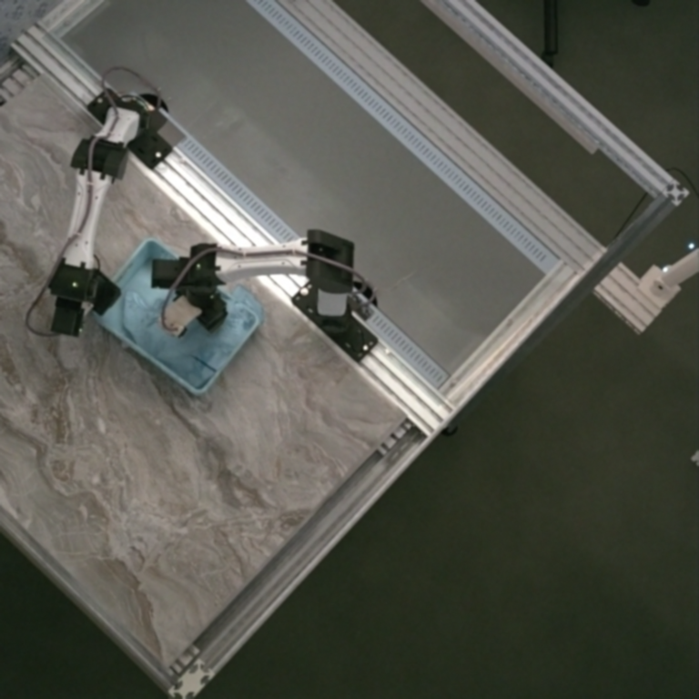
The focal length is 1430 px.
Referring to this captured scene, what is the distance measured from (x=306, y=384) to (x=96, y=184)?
2.095 ft

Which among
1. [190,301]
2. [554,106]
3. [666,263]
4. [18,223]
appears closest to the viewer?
[554,106]

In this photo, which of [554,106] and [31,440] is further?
[31,440]

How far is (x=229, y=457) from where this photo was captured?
9.678 feet

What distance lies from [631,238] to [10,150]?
55.81 inches

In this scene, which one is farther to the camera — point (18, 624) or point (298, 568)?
point (18, 624)

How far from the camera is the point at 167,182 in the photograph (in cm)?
309.2

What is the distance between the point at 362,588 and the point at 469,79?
4.855ft

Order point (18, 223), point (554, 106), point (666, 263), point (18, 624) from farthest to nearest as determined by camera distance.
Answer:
point (666, 263)
point (18, 624)
point (18, 223)
point (554, 106)

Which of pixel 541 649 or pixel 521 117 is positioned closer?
pixel 541 649

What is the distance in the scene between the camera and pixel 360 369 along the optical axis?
3.032 m

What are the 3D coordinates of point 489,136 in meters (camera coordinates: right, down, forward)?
(0.397, -0.604, 4.058)

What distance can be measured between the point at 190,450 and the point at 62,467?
261mm

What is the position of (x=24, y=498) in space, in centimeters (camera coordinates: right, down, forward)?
(-65.5, 30.0, 287.7)

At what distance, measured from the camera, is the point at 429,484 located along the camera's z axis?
378.6 cm

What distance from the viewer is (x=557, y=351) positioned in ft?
12.871

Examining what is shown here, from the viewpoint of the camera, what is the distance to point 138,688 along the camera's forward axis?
3565 mm

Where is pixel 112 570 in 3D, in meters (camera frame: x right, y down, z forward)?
(-0.475, 0.442, 2.864)

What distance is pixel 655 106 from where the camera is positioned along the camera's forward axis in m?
4.147

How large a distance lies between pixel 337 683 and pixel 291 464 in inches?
35.74

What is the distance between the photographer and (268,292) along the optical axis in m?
3.048

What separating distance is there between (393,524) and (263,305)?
94.7 centimetres

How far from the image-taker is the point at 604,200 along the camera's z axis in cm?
405.3
